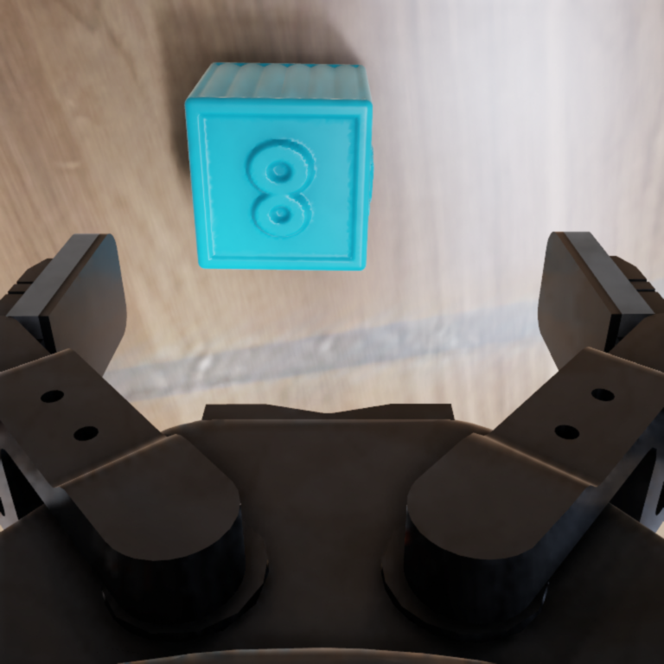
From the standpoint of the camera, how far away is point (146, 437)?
76 mm

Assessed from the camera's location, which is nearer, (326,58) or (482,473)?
(482,473)

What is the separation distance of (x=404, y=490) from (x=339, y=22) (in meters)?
0.21

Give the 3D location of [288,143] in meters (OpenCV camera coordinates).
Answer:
(-0.013, -0.055, 0.217)

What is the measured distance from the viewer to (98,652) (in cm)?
6.1

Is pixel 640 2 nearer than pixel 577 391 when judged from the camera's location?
No

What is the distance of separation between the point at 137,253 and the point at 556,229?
0.17 metres

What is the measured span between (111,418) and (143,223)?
222 mm

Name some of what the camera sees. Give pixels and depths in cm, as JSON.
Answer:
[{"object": "teal cube", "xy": [275, 172], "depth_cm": 22.2}]

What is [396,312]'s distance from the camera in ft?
1.02

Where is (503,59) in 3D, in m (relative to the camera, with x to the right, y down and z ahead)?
(0.060, -0.095, 0.258)

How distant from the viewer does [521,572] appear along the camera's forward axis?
0.198 feet

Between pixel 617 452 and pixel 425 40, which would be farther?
pixel 425 40

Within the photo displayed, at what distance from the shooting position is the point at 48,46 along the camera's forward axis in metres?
0.26

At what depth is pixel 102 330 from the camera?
5.45 inches

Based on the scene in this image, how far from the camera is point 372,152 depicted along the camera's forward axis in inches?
9.29

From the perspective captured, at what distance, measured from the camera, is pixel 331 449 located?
0.08m

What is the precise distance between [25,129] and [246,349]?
121mm
